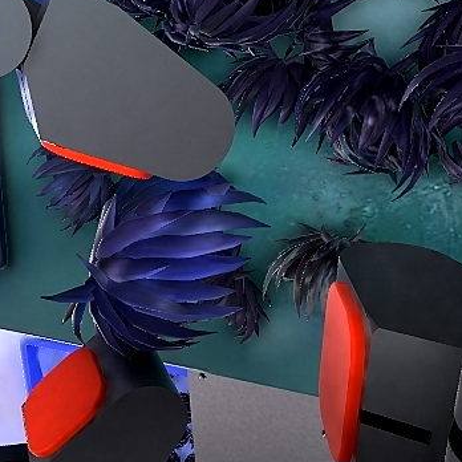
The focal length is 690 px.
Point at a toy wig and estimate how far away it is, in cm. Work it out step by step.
Pixel: (158, 219)
Edge pixels: (113, 347), (221, 176)
Size in the image = sqrt((221 - 113)^2 + (347 - 176)^2) = 202 px
Physical size ≈ 5.6 cm
Distance from the camera = focal length * physical size / size in the image = 690 * 5.6 / 202 = 19.1 cm
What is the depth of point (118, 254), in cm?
18.2
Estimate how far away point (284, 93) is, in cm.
31.0
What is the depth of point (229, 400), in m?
0.76
